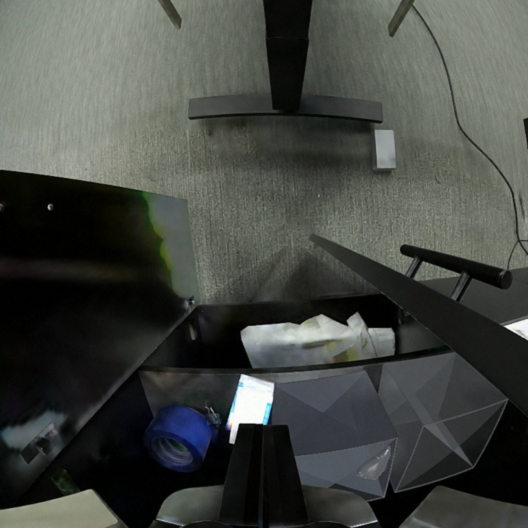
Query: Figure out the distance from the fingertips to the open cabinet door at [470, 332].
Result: Around 91 millimeters.
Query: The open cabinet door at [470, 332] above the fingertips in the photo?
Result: Yes.
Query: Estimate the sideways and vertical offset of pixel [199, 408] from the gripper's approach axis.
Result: Left: 114 millimeters, then down: 188 millimeters.
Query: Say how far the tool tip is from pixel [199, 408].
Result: Around 422 millimeters.
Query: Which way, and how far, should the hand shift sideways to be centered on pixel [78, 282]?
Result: Left: 239 millimeters.
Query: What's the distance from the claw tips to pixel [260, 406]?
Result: Around 335 millimeters.
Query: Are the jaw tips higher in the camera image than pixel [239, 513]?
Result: Yes.
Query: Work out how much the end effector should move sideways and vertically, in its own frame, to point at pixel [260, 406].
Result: Left: 5 millimeters, then down: 147 millimeters.
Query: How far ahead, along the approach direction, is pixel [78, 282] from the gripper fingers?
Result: Around 221 millimeters.
